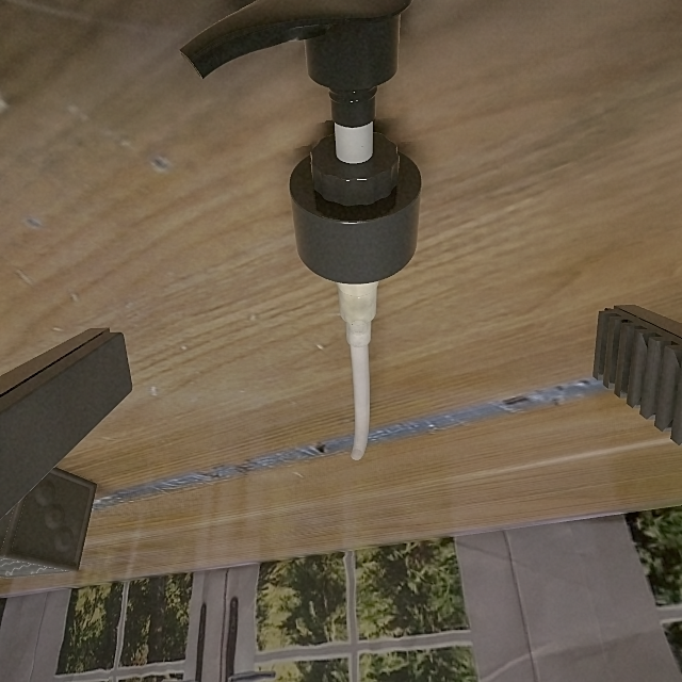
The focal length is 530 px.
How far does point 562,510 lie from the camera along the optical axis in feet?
1.454

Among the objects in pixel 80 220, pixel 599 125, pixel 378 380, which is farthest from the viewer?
pixel 378 380

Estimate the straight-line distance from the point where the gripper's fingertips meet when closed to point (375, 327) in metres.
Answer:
0.105

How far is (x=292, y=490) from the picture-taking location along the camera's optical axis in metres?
0.376

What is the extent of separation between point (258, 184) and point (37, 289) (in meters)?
0.089

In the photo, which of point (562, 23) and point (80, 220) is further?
point (80, 220)

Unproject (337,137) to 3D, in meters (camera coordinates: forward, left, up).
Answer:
(0.110, 0.001, 0.042)

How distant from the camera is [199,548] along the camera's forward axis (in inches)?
21.10

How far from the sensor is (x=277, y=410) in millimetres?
261

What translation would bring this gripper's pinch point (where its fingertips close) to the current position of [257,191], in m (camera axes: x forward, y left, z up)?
(0.046, 0.026, 0.042)

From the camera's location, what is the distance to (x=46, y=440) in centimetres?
7.0

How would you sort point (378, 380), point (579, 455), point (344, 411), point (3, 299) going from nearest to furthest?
point (3, 299)
point (378, 380)
point (344, 411)
point (579, 455)

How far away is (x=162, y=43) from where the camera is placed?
10.9cm

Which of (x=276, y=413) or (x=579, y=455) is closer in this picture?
(x=276, y=413)

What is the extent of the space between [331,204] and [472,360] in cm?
12.8

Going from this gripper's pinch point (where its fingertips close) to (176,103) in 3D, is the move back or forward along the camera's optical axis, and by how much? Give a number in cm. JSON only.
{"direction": "forward", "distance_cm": 2.4}

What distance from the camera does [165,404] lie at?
252 millimetres

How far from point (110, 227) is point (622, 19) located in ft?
0.441

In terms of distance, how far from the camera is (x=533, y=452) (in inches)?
12.63

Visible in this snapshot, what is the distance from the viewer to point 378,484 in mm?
368

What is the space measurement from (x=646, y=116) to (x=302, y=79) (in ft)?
0.266

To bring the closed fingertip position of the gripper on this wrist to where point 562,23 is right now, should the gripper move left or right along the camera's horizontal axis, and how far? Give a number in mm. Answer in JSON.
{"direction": "right", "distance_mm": 41}

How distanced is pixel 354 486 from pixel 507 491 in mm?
115

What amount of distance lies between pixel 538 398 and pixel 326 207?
7.13 inches

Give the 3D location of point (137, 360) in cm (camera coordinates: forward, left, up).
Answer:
(21.7, 8.2, -0.8)

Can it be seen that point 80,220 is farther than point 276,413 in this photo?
No

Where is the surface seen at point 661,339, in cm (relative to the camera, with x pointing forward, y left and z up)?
(7.5, -4.5, 0.0)
